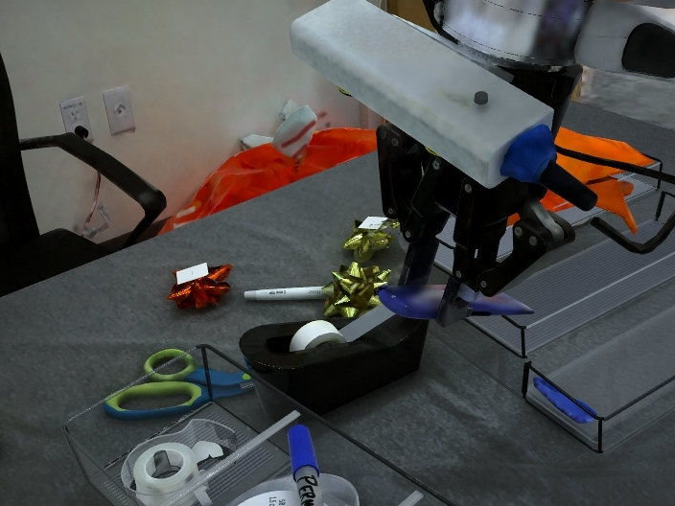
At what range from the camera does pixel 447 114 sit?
0.33 meters

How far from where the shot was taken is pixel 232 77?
2272mm

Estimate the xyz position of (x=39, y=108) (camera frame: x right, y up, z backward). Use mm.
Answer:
(-733, 355, -1961)

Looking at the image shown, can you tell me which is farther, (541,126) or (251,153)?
(251,153)

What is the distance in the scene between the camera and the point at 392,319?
652 mm

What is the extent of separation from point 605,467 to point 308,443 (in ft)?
0.69

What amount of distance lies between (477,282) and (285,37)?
2000 mm

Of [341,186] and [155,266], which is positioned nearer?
[155,266]

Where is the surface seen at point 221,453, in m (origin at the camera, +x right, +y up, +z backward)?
(-0.085, -0.148, -0.585)

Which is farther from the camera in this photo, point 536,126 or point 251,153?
point 251,153

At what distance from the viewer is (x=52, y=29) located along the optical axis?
6.266 ft

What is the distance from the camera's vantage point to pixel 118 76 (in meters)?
2.06

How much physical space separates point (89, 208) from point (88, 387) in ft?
5.12

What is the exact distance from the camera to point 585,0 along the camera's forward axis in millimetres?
353

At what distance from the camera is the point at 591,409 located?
0.59 m

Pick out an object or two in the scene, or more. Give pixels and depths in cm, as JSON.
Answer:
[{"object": "white pen", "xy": [302, 291], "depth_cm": 75.8}, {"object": "tape roll", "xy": [322, 329], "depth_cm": 61.1}, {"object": "red gift bow", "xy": [190, 287], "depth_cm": 74.9}]

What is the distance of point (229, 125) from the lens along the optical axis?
2325 millimetres

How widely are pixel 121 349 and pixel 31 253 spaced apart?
32.00 inches
